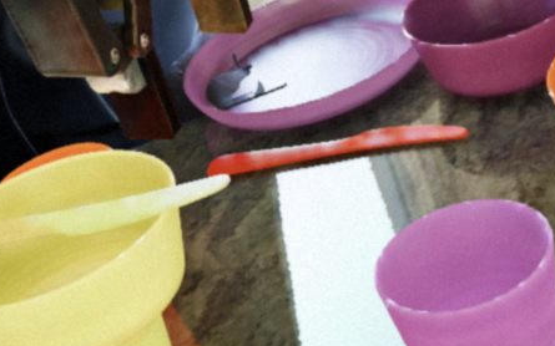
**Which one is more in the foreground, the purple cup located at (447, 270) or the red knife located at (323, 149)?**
The purple cup.

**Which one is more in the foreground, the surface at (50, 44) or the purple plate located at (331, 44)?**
The surface at (50, 44).

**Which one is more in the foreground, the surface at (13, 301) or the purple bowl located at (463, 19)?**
The surface at (13, 301).

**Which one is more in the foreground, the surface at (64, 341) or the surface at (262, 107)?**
The surface at (64, 341).

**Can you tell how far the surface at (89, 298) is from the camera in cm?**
53.5cm.

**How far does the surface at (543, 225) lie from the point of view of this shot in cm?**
54.3cm.

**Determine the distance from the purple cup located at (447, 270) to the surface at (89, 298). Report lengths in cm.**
16.0cm.

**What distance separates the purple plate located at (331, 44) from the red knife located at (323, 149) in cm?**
15.6cm.

